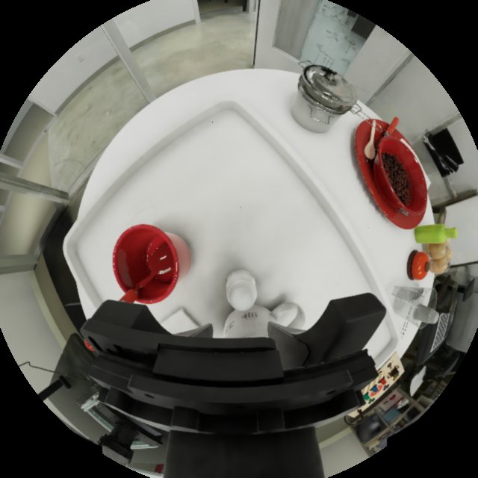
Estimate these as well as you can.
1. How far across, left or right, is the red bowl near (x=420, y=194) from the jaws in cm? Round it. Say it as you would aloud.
Right by thirty-eight centimetres
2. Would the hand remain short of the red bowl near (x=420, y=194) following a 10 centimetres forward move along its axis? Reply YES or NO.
YES
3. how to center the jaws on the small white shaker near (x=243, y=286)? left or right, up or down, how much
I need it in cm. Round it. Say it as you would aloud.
Right by zero centimetres and up by one centimetre
